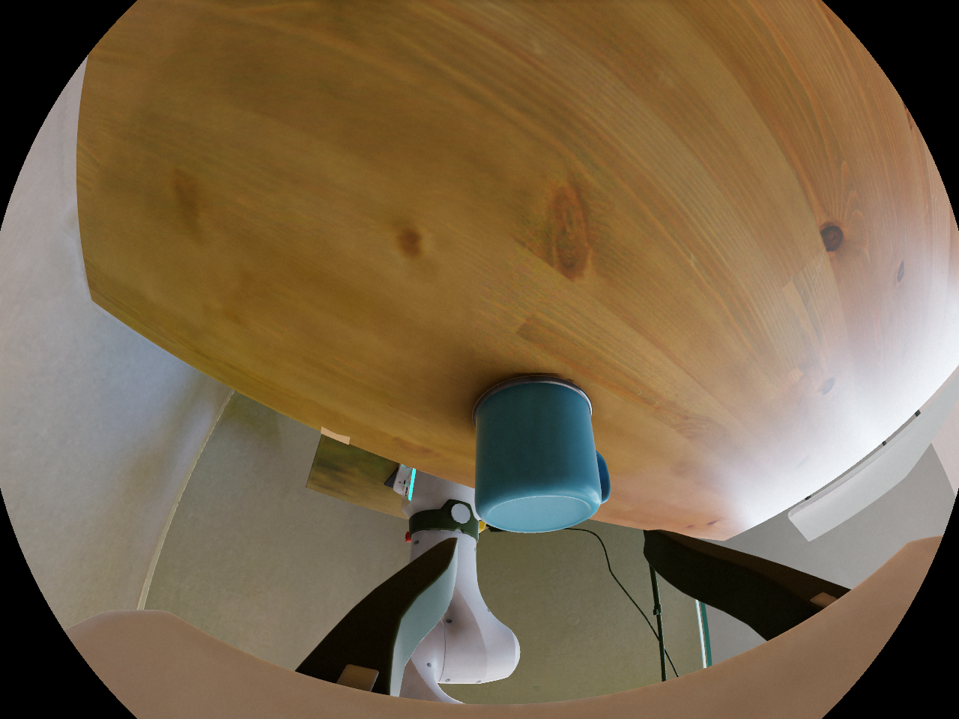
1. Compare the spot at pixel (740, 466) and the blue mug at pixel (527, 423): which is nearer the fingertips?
Looks like the blue mug.
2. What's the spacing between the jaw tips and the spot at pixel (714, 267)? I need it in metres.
I'd put it at 0.171 m.
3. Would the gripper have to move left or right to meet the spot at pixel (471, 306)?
The spot at pixel (471, 306)? left.
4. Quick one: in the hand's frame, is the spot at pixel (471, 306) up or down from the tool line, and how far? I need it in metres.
Shift 0.119 m up.
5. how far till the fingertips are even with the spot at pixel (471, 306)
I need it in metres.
I'd say 0.041 m.
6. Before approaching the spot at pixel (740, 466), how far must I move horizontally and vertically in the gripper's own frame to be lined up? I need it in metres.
The gripper should go 0.288 m right and 0.020 m down.
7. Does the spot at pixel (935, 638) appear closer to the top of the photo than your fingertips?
No.
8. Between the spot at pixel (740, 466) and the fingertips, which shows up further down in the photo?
In the photo, the fingertips appear further down.
